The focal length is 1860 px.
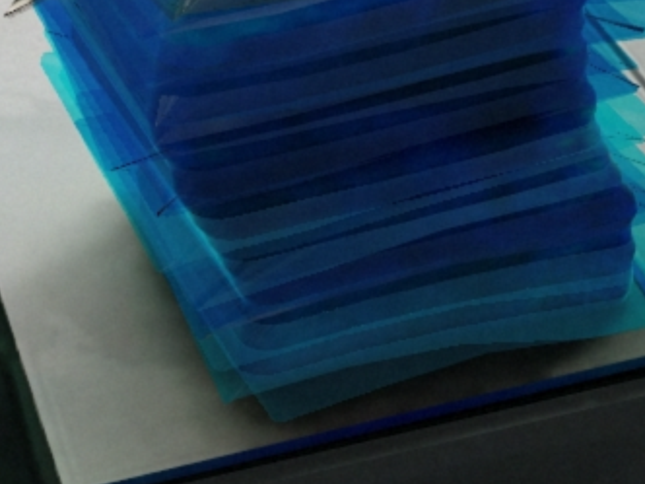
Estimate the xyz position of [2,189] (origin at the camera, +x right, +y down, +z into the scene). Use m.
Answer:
(-0.101, -0.017, 0.591)

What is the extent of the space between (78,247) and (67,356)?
0.05 m

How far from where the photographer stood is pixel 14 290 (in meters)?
0.54

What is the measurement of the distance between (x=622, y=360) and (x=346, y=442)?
81mm

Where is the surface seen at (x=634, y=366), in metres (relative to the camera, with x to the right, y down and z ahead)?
(0.086, 0.034, 0.511)

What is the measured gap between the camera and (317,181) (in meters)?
0.47

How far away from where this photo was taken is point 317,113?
461 mm

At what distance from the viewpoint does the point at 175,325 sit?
0.53 metres

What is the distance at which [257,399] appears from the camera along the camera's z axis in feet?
1.64

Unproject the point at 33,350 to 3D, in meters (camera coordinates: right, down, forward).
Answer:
(-0.080, 0.030, 0.520)

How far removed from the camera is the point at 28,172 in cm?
59.9

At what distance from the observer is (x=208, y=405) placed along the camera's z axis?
49.8 cm

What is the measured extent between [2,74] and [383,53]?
235 millimetres

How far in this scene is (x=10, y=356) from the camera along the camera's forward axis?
525 mm

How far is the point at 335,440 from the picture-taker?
0.49 meters
